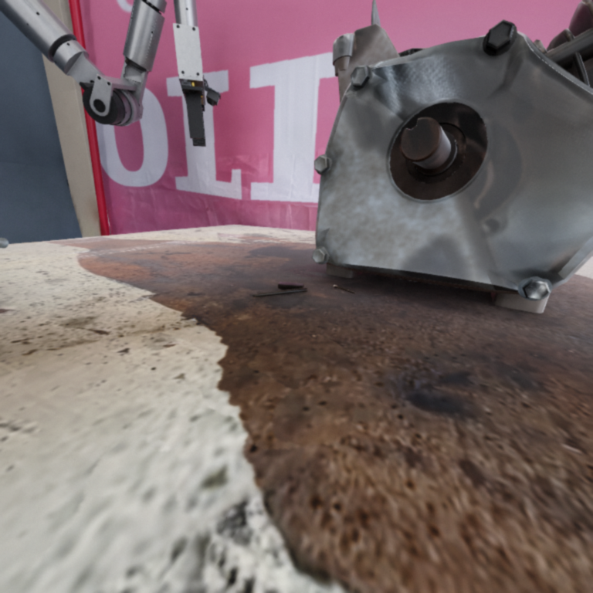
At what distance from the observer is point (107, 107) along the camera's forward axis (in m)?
0.51

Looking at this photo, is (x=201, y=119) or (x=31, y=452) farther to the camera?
(x=201, y=119)

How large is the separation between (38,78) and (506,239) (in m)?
1.46

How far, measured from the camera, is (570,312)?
0.653 ft

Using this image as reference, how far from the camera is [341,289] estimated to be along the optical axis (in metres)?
0.23

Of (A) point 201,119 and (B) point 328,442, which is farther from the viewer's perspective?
(A) point 201,119

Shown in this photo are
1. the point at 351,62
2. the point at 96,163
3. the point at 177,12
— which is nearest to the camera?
the point at 351,62

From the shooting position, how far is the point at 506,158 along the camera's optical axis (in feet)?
0.53

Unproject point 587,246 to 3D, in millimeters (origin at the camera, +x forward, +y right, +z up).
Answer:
(146, 156, 27)

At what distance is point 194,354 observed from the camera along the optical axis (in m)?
0.12

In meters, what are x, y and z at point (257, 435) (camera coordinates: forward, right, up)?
(0.081, -0.012, -0.041)

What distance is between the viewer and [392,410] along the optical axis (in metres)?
0.09

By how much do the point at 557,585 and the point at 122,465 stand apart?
0.317 feet

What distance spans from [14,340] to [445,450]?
182 millimetres

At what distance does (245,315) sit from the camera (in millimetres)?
167

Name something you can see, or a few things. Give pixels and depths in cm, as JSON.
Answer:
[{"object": "cover bolt", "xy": [360, 71], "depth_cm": 18.9}]

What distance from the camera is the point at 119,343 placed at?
0.13 m

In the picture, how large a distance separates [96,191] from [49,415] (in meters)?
1.17
